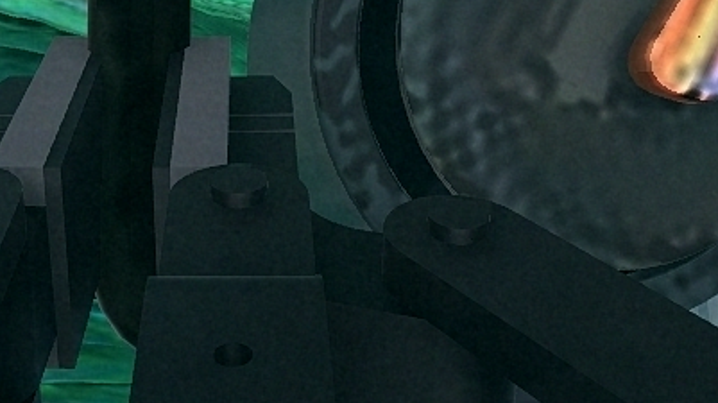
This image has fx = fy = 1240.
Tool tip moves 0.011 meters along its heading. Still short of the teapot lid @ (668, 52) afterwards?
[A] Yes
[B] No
[A] Yes
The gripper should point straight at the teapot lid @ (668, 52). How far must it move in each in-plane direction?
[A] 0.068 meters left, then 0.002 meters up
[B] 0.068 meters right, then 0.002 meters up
[B] 0.068 meters right, then 0.002 meters up
